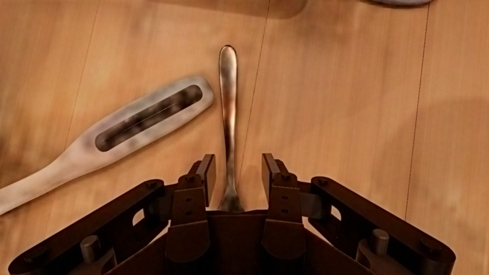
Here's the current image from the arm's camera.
Prompt: To aim the TCP right at the thin utensil seen at <229, 82>, is that up or down in the image?
Response: up

Prompt: Find the depth of the thin utensil seen at <229, 82>. A rough figure will do.
Response: about 18 centimeters

Prompt: Does the point at <410, 42> lie left or right of the jaws?
Response: right

Prompt: How far ahead of the fingertips, along the approach axis, is the point at <251, 5>? A rough figure will do.
Response: about 8 centimeters

Prompt: To center the gripper on the point at <251, 5>, go left or right?
Response: right

Prompt: Which ways, and how much each, should the gripper shift so its fingertips land on the point at <233, 96>? A rough figure will do.
Response: 0 centimeters to the left, 5 centimeters up, 4 centimeters forward

Prompt: In the wrist image, what vertical offset does the point at <251, 5> have from the end effector's pointing axis? A rough figure will do.
Response: 13 centimeters up

